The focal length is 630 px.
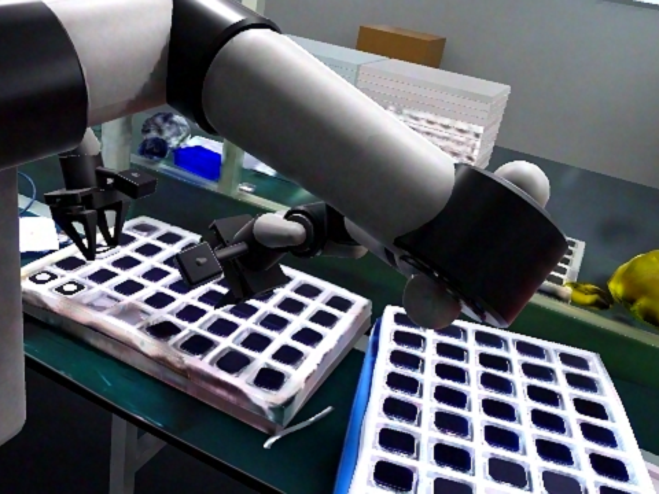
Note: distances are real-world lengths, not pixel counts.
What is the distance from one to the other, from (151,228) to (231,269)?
47.2 centimetres

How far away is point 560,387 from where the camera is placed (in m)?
0.889

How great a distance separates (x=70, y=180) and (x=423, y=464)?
572mm

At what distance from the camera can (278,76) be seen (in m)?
0.383

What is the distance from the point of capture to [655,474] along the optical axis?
84.2cm

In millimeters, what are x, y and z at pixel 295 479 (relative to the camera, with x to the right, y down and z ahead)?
(-40, 276, 746)

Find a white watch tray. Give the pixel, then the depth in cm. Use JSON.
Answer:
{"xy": [109, 316], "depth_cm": 87.4}

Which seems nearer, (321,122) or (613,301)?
(321,122)

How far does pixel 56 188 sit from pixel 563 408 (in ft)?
3.654

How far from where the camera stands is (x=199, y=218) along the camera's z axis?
4.494 feet

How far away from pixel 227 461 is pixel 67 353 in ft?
0.974

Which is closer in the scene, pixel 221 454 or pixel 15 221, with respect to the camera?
pixel 15 221

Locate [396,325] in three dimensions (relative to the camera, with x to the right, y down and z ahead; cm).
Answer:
(10.1, 12.1, 97.0)

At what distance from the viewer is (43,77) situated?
0.337 meters

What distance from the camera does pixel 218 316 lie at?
37.14 inches

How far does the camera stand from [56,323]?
919 mm

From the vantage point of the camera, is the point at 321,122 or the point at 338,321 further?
the point at 338,321

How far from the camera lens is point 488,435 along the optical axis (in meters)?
0.764
